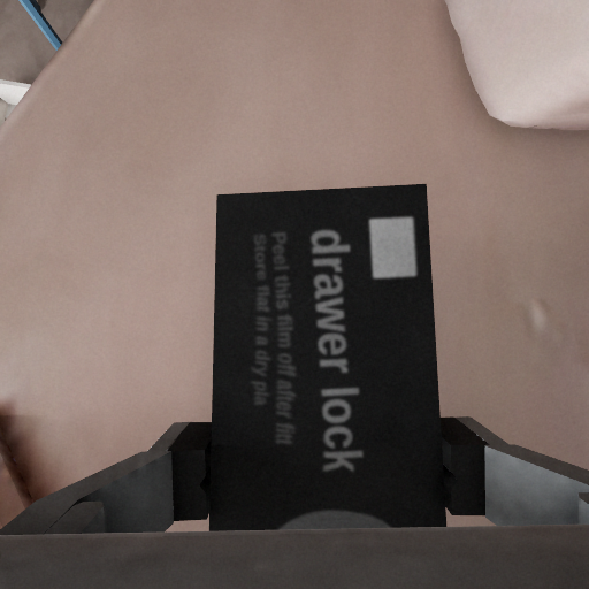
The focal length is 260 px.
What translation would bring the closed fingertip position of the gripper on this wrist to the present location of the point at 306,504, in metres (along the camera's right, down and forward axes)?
(-0.005, 0.008, -0.016)

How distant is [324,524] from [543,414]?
0.381 ft

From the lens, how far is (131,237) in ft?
0.39

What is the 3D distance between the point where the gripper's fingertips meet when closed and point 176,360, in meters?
0.07

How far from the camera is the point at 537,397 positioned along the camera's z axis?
0.387ft

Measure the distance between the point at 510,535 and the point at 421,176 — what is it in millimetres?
125

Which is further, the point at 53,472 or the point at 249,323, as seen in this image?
the point at 53,472

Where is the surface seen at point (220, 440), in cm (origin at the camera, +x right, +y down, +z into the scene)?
(-1.9, 3.8, 6.8)

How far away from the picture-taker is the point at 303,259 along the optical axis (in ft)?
0.22

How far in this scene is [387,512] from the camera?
0.07m

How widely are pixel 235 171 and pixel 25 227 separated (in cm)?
9.9

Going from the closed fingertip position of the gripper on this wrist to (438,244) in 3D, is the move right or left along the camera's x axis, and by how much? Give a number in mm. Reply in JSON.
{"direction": "right", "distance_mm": 57}

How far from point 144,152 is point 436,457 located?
160mm

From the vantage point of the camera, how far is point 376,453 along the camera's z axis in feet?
0.22

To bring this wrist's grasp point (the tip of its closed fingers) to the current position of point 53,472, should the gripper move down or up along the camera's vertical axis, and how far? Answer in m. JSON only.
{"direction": "down", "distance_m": 0.034}

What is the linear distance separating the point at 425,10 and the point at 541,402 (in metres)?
0.19

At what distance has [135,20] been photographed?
0.12m

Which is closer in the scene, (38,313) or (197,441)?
(197,441)

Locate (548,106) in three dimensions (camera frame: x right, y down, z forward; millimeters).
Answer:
(96, -71, 98)

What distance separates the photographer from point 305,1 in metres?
0.12

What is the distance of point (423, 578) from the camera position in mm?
27

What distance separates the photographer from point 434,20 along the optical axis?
0.12m

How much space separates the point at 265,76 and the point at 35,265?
0.14 m

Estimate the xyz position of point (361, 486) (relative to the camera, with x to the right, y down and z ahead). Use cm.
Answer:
(1.7, 5.0, 6.8)

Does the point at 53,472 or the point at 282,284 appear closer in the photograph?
the point at 282,284
